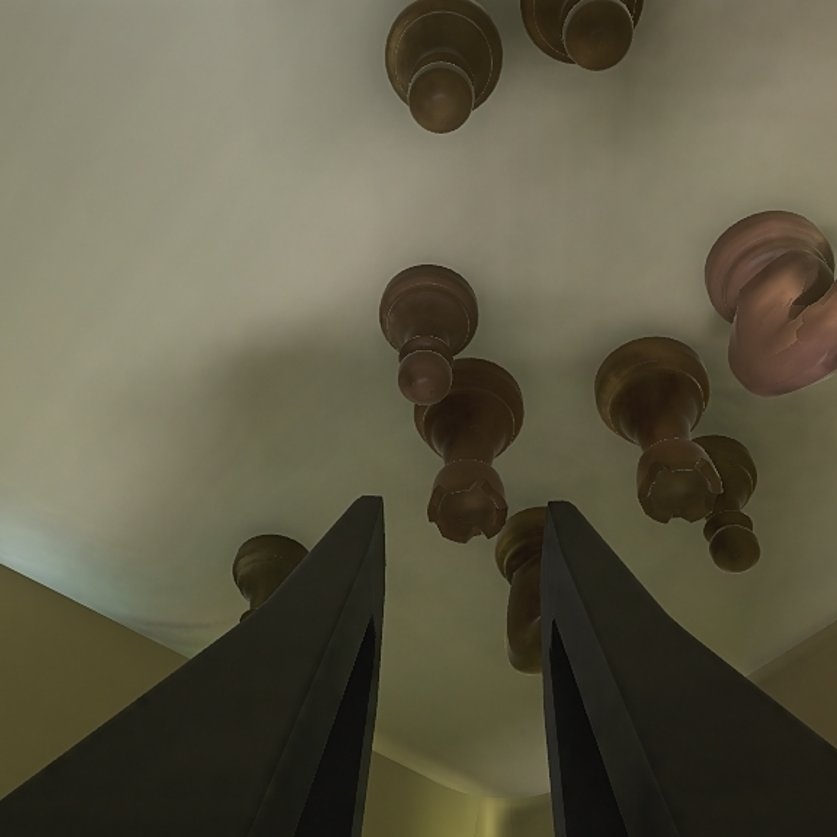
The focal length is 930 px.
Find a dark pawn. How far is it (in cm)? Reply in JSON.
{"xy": [435, 61], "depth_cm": 9.3}
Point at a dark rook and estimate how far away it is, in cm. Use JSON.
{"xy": [478, 439], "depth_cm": 12.1}
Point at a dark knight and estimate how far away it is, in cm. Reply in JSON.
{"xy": [772, 316], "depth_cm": 10.7}
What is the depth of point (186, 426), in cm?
13.8
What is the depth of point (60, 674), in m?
0.150
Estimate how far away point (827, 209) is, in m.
0.115
